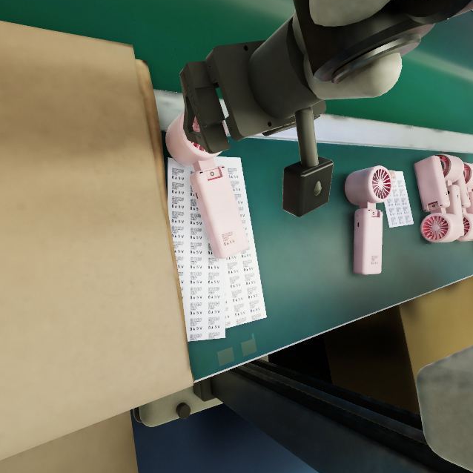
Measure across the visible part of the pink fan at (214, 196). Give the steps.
True span ≈ 17.1 cm
Edge pixels: (178, 115), (239, 252)
Span in pixels = √((239 − 178)² + (252 − 115)²) = 150 px
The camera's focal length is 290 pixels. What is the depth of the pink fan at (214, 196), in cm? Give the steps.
Depth = focal length × true span / span in pixels = 290 × 17.1 / 150 = 33.1 cm
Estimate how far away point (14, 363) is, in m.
0.25
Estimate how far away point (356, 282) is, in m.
0.51
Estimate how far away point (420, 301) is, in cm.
84.2
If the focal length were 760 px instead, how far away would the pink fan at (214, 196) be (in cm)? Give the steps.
Depth = focal length × true span / span in pixels = 760 × 17.1 / 150 = 86.6 cm
